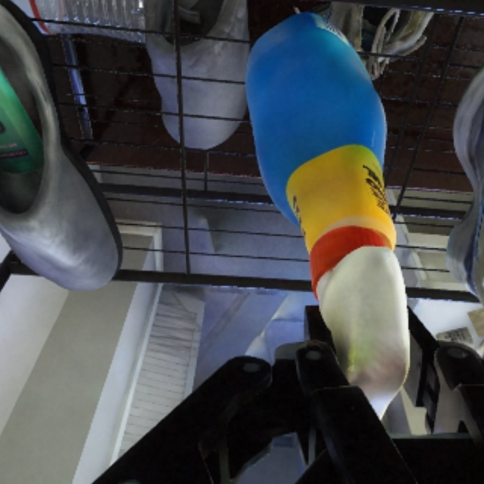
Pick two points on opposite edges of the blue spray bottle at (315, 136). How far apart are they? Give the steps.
True size ≈ 7.0 cm
Endpoints: (255, 147), (385, 124)
Size in the image = sqrt((385 - 255)^2 + (147 - 124)^2) = 132 px
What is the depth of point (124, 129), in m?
0.68
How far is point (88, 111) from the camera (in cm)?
66.3
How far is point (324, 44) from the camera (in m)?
0.23
